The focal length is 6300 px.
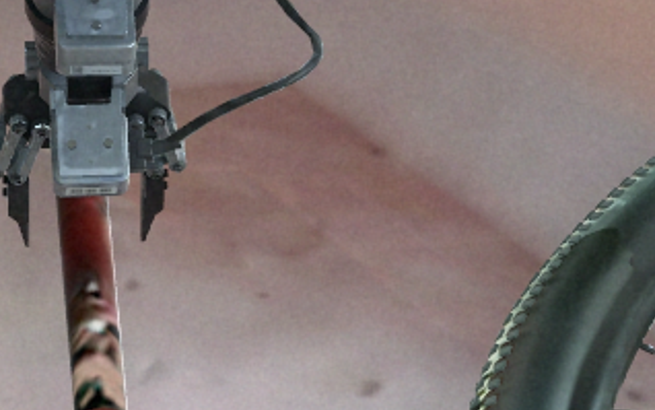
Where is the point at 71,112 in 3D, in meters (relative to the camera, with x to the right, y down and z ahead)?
(-0.140, -0.051, 3.445)

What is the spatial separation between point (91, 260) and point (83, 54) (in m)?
0.26

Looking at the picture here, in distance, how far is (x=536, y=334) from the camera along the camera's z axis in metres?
3.53

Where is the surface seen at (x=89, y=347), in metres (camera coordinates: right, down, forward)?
(-0.134, 0.080, 3.542)

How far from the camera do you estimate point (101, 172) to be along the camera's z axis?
343.4cm

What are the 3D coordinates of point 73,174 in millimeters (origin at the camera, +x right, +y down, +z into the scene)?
(-139, -17, 3433)

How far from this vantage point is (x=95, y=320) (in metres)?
3.56

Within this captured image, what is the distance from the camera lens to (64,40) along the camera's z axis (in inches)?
131.89

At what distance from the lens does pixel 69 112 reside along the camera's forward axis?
3.44 meters

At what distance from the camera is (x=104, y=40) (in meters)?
3.35

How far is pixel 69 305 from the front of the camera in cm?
357.5

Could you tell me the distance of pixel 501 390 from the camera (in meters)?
3.51

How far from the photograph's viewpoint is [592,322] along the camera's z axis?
354.0 cm
